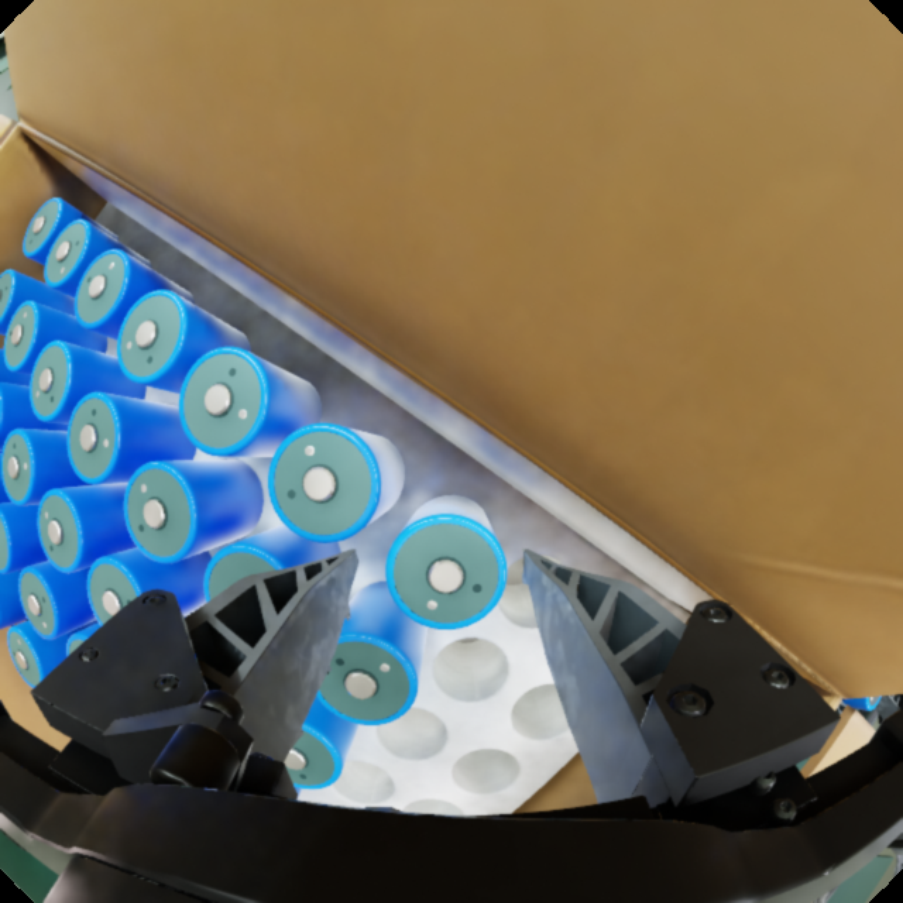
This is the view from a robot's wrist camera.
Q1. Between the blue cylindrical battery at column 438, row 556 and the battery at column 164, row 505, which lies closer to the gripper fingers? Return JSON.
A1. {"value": "blue cylindrical battery"}

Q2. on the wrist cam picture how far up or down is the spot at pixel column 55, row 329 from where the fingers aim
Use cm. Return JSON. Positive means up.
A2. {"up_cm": 9}

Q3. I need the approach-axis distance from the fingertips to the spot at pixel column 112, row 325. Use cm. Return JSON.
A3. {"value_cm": 4}

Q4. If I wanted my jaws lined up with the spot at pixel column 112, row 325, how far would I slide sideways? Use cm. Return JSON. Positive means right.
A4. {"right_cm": -15}

